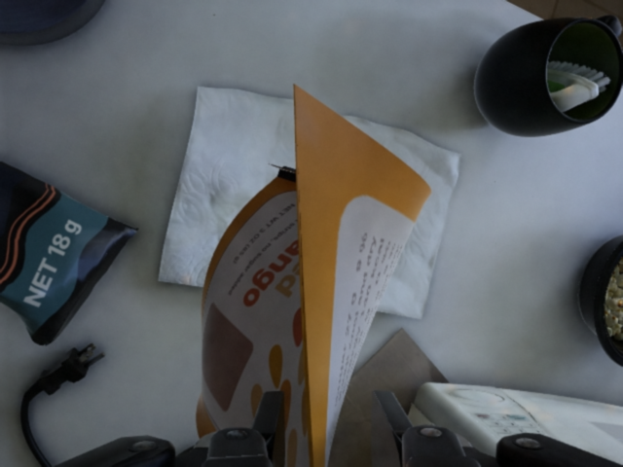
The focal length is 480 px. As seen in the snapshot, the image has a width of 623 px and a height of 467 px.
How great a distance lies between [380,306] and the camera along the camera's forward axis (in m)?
0.49

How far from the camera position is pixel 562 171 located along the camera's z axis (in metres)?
0.56

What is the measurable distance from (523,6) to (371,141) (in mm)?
1492

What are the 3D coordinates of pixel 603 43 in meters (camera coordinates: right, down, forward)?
(0.259, -0.169, 0.430)

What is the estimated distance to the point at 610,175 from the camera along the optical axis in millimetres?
580

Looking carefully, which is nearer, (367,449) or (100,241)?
(100,241)

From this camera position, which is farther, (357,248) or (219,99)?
(219,99)

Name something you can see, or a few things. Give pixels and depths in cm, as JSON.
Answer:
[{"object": "black snack packet", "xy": [49, 257], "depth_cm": 36.3}, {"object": "black power plug", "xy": [74, 368], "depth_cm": 41.1}, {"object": "dried mango bag", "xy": [306, 294], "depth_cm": 9.7}]

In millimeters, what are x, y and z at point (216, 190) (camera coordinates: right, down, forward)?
(-85, -39, 433)

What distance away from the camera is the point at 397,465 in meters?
0.10

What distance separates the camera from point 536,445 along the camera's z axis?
0.315 ft

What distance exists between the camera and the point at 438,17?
48.2 cm

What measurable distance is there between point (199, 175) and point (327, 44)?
0.17 metres

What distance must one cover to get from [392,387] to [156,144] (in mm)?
354

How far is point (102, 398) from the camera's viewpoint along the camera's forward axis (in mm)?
447

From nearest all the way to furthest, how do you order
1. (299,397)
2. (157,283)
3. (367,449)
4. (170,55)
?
(299,397) < (170,55) < (157,283) < (367,449)

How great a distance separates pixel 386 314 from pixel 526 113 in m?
0.24

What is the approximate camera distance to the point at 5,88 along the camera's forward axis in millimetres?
384
